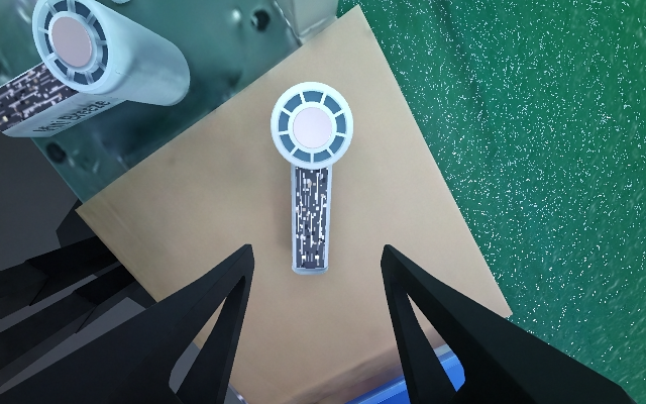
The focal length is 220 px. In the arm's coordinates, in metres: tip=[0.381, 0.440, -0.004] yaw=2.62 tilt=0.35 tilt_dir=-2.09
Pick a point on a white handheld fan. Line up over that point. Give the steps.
White handheld fan: at (311, 150)
Spot straight below the gripper: (317, 219)
Offset right in the picture ≈ -0.005 m
Offset up in the picture ≈ 0.053 m
Picture right, in the arm's axes = (cos(yaw), sin(yaw)) = (cos(2.62), sin(2.62)) = (-0.867, 0.498)
Picture up, in the arm's axes = (-sin(yaw), cos(yaw)) = (-0.498, -0.867)
Move = offset right · picture right + offset up · picture up = -0.005 · (-0.867, 0.498) + 0.053 · (-0.498, -0.867) = (-0.022, -0.048) m
Goal = tip + move = (0.381, 0.440) + (-0.022, -0.048) = (0.359, 0.392) m
Distance to move = √((-0.022)² + (-0.048)²) = 0.053 m
Lined up before moving (within 0.02 m)? 0.053 ≥ 0.02, so no
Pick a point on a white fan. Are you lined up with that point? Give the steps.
White fan: at (121, 63)
Spot straight below the gripper: (317, 219)
Offset right in the picture ≈ -0.118 m
Offset up in the picture ≈ 0.101 m
Picture right, in the arm's axes = (cos(yaw), sin(yaw)) = (cos(2.62), sin(2.62)) = (-0.867, 0.498)
Picture up, in the arm's axes = (-sin(yaw), cos(yaw)) = (-0.498, -0.867)
Move = offset right · picture right + offset up · picture up = -0.118 · (-0.867, 0.498) + 0.101 · (-0.498, -0.867) = (0.052, -0.146) m
Goal = tip + move = (0.381, 0.440) + (0.052, -0.146) = (0.433, 0.294) m
Distance to move = √(0.052² + (-0.146)²) = 0.155 m
Lined up (within 0.02 m)? 0.155 ≥ 0.02, so no
